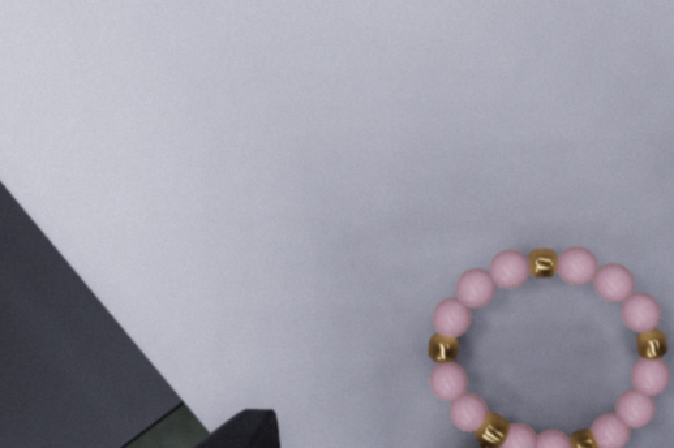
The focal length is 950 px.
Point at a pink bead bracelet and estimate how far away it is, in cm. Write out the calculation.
Pixel: (546, 261)
Edges: (431, 390), (665, 338)
Size in pixels = √((665 - 431)² + (390 - 338)²) = 240 px
Actual size ≈ 2.6 cm
Distance from the camera = focal length × actual size / size in pixels = 950 × 2.6 / 240 = 10.3 cm
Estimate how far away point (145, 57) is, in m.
0.100
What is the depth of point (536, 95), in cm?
10.1
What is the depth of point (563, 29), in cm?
10.0
